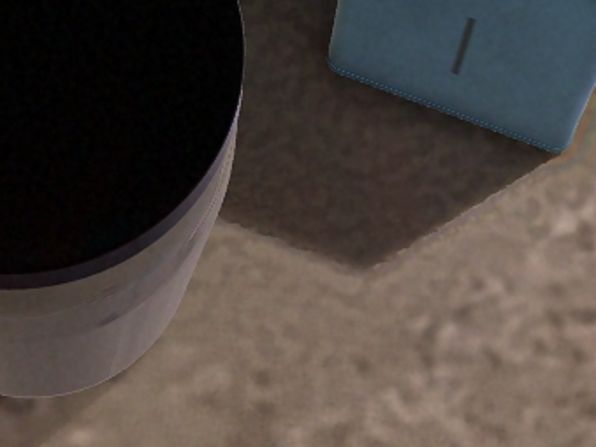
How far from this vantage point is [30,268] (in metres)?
0.644

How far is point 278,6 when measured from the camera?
85.8 centimetres

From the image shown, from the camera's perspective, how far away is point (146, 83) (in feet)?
2.160

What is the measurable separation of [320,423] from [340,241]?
0.189 ft

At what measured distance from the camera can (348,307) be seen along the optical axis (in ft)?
2.726

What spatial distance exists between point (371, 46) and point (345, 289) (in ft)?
0.246

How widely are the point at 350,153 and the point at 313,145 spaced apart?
12 millimetres

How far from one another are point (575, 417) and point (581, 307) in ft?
0.115

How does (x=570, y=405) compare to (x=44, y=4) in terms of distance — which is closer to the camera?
(x=44, y=4)

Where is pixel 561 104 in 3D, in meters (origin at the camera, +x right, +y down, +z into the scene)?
(0.079, -0.035, 0.811)

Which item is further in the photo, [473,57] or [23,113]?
[473,57]

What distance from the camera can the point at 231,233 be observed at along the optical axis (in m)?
0.835

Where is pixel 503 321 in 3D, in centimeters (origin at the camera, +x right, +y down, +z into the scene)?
(6.3, 3.0, 83.3)

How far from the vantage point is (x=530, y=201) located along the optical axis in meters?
0.845

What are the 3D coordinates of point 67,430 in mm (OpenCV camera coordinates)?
(-69, 62, 814)

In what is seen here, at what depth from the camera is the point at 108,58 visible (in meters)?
0.660

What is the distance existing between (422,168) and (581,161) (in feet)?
0.164

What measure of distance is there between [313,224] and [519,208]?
0.064 meters

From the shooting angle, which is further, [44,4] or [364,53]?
[364,53]

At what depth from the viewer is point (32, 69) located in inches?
25.90

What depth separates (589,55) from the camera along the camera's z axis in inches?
30.32
